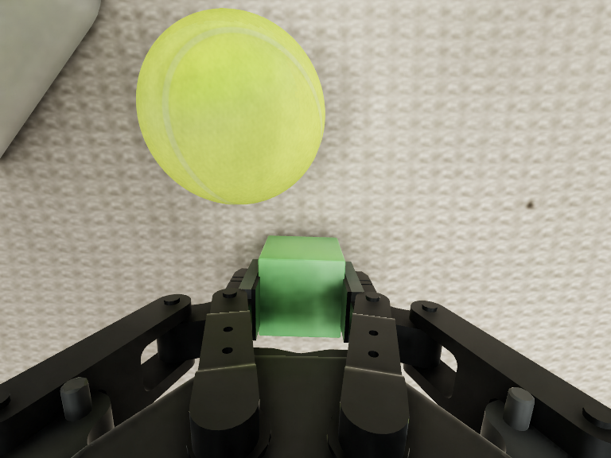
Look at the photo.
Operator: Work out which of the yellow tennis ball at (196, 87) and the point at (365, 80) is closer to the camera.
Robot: The yellow tennis ball at (196, 87)
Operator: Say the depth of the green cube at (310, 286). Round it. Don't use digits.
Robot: Thirteen centimetres
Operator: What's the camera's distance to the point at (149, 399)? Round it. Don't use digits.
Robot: Nine centimetres
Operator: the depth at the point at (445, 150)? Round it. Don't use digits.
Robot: Sixteen centimetres
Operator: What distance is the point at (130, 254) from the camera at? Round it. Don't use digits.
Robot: Seventeen centimetres
